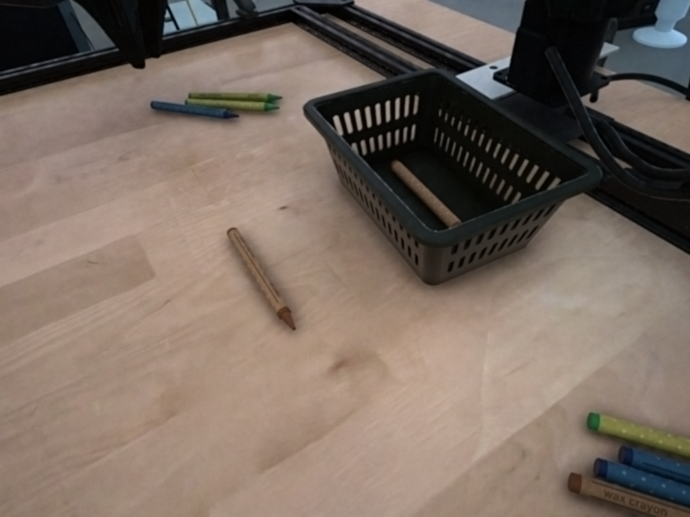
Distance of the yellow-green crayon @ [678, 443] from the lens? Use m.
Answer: 0.185
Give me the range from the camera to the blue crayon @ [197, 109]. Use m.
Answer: 0.405
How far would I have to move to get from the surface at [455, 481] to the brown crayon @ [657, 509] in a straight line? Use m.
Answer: 0.075
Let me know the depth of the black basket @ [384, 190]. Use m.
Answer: 0.229
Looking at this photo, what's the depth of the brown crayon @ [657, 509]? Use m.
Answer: 0.169
